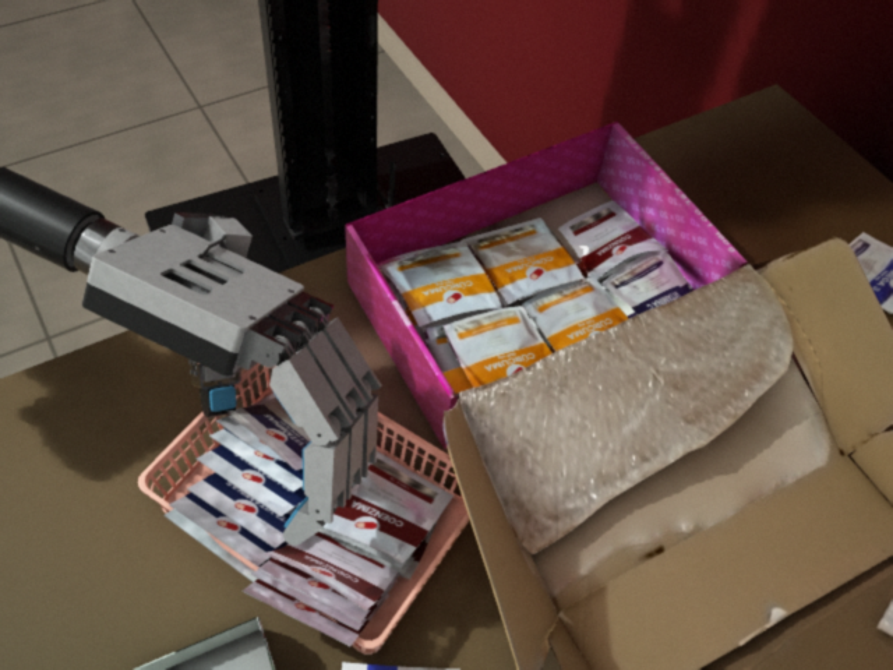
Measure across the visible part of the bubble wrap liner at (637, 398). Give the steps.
Actual size ≈ 12.4 cm
Opposite edges: (607, 329), (668, 466)
Size in pixels = √((668 - 607)² + (466 - 329)²) = 150 px
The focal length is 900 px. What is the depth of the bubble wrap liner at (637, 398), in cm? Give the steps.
Depth = focal length × actual size / size in pixels = 900 × 12.4 / 150 = 74.4 cm
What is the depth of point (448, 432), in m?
0.642
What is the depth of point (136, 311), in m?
0.581
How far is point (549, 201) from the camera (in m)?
0.971
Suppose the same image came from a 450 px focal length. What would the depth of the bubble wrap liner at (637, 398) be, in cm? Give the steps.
Depth = focal length × actual size / size in pixels = 450 × 12.4 / 150 = 37.2 cm
